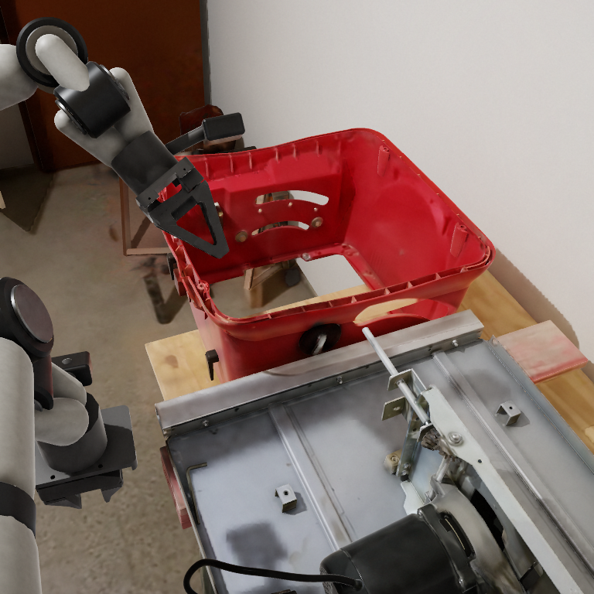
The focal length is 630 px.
the surface at (574,86) camera depth (cm): 110.2
d_depth(the surface at (302,176), the thick black cable at (329,578)) (cm): 67.0
distance camera to the surface at (398,192) (cm): 128.2
the surface at (98,440) z distance from camera (cm): 55.1
the surface at (39,25) distance to camera (cm): 59.2
the surface at (462,305)/the surface at (127,422) farther from lens: surface at (462,305)
dist the surface at (127,422) to the thick black cable at (329,578) (cm): 26.4
